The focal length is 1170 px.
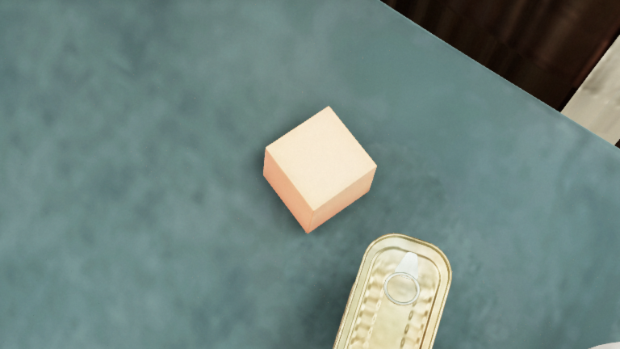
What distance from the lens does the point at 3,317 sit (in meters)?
0.735

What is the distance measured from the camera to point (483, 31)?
0.968 metres

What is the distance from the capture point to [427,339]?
66.0 cm

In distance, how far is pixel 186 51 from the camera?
798 millimetres

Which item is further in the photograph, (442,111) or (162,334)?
(442,111)

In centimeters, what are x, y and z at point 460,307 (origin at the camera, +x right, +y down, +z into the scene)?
(9.7, 8.6, 75.2)

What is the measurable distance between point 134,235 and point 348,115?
16.5cm

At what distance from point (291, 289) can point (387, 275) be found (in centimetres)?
10.0

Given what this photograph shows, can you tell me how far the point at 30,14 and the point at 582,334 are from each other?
42.8 cm

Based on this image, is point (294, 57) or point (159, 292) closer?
point (159, 292)

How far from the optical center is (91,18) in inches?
31.59

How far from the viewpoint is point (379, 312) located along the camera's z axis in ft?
2.173

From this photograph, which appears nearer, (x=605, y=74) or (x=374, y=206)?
(x=374, y=206)

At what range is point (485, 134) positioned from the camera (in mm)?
792

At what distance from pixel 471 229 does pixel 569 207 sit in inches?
2.69

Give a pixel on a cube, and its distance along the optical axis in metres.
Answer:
[329,156], 0.728 metres

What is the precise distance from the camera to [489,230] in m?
0.770

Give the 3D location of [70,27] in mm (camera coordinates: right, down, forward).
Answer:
(-164, -101, 799)
